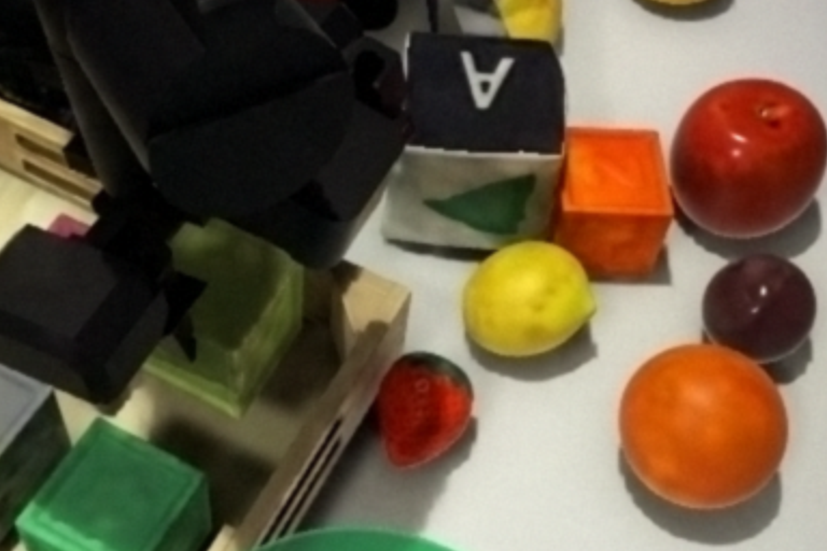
Ranking the green block at pixel column 87, row 539 and the dark purple fruit at pixel column 765, row 295 by distance from the camera, which comes out farther?
The dark purple fruit.
How far should the jaws open to grab the orange fruit at pixel column 720, row 450?
Around 0.070 m.
Using depth, how far is the green block at pixel column 87, row 539 from the red round fruit at pixel column 754, row 153?
Around 0.354 m.
